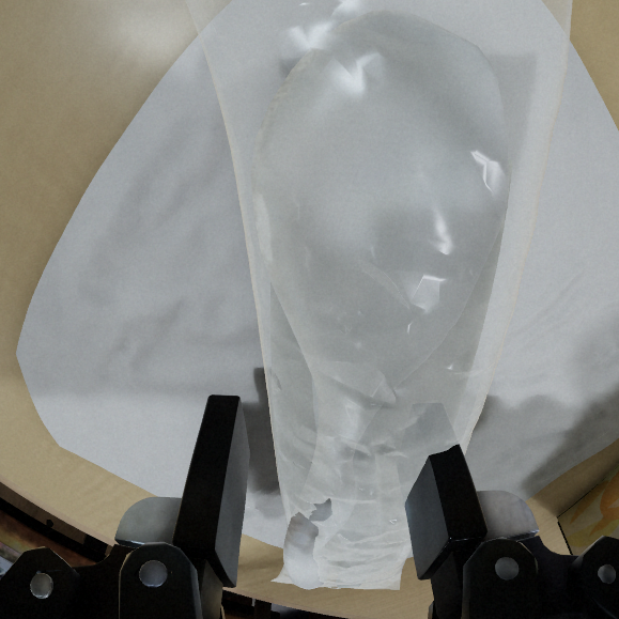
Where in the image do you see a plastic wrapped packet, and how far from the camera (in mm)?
(402, 59), 30 mm

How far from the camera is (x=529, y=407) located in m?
0.109

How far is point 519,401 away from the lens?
0.107 metres

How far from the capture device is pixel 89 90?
6.4cm

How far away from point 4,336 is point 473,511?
142 mm

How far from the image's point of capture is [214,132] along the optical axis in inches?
2.73

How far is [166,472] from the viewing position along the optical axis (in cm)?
12.6

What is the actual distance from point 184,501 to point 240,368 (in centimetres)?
4.8

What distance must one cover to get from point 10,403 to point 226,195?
126 mm

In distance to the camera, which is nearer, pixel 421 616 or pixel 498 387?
pixel 498 387

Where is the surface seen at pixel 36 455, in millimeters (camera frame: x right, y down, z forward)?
(-127, 65, 129)

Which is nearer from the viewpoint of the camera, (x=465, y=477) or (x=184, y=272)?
(x=465, y=477)

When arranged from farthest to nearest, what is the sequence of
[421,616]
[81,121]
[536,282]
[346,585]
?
[421,616], [346,585], [536,282], [81,121]

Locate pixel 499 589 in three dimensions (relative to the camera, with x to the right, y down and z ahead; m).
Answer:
(0.027, 0.039, 0.036)

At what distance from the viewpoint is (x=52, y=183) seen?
0.243ft

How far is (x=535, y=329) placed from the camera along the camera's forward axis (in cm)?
9.4

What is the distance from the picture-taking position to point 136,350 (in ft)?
0.315

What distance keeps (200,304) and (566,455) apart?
15.8 cm
